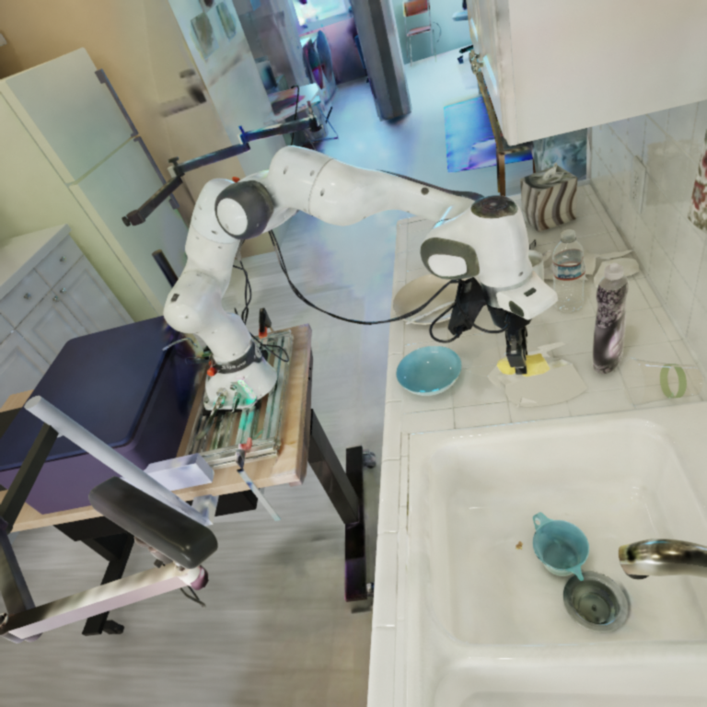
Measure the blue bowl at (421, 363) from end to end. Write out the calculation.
Real size ≈ 14.3 cm
Edge pixels: (396, 370), (461, 370)
Apparent size = 461 - 396 = 65 px
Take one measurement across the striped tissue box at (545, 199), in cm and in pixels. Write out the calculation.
Real size ≈ 15.9 cm
Edge pixels: (522, 207), (577, 188)
Apparent size = √((577 - 522)² + (207 - 188)²) = 58 px
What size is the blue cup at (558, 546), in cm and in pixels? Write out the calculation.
Real size ≈ 10.0 cm
Edge pixels: (552, 573), (564, 520)
Apparent size = √((564 - 552)² + (573 - 520)²) = 54 px
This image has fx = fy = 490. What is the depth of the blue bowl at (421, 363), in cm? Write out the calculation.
Distance from the camera = focal length · real size / apparent size = 490 · 14.3 / 65 = 107.8 cm
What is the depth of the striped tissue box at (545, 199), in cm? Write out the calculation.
Distance from the camera = focal length · real size / apparent size = 490 · 15.9 / 58 = 134.3 cm
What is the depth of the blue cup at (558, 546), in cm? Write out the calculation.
Distance from the camera = focal length · real size / apparent size = 490 · 10.0 / 54 = 90.7 cm
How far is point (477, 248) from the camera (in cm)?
78.8
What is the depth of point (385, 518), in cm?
89.6
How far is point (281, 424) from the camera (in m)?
1.31
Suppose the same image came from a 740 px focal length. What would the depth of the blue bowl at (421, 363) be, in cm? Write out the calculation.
Distance from the camera = focal length · real size / apparent size = 740 · 14.3 / 65 = 162.8 cm
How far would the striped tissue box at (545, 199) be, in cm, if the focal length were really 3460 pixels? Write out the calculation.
Distance from the camera = focal length · real size / apparent size = 3460 · 15.9 / 58 = 948.5 cm
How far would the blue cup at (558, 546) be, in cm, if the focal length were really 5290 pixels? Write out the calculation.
Distance from the camera = focal length · real size / apparent size = 5290 · 10.0 / 54 = 979.6 cm
